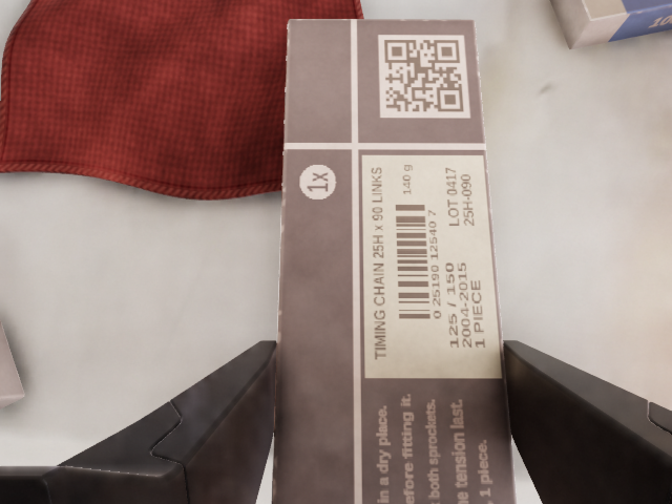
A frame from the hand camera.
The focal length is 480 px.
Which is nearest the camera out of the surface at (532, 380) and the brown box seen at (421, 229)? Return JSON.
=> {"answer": "surface at (532, 380)"}
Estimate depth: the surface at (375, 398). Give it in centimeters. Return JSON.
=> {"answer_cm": 10.0}
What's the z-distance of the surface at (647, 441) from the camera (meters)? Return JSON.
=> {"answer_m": 0.062}
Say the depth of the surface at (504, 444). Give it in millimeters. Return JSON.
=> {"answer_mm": 98}
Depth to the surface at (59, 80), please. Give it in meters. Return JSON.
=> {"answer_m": 0.166}
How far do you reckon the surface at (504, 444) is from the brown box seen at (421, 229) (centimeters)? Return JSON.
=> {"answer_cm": 4.9}
